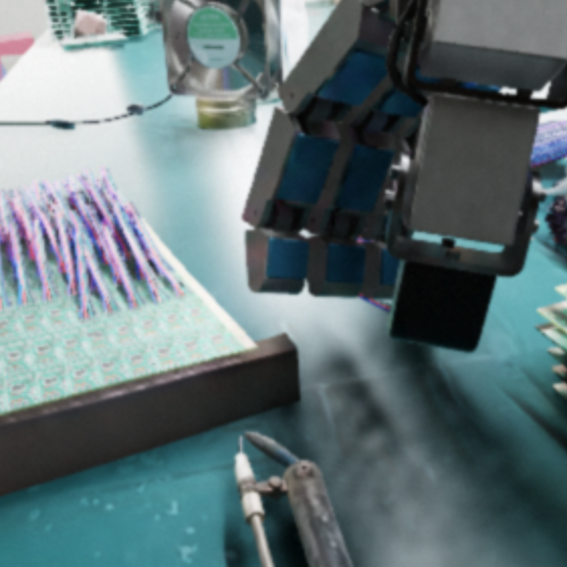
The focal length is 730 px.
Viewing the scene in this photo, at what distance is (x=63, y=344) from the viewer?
1.060ft

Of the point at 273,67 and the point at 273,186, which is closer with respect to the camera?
the point at 273,186

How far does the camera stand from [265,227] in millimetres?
352

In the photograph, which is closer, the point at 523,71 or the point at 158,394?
the point at 523,71

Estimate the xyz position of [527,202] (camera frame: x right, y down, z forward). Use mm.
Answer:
(62, -21, 187)

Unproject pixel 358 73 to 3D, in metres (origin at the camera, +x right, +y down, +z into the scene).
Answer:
(0.031, -0.087, 0.304)

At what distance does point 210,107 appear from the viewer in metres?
0.76

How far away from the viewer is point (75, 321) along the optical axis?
1.126ft

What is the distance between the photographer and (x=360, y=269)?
0.36 m

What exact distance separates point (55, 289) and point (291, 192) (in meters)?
0.13

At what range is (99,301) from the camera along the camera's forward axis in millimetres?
363

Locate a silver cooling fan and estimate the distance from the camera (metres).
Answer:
(208, 17), 0.732 metres

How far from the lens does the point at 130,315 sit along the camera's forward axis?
347 millimetres

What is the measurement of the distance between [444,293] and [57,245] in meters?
0.29

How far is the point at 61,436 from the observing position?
0.936ft

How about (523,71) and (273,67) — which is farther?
(273,67)

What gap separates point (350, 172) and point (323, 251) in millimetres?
40

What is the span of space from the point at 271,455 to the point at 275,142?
0.14 metres
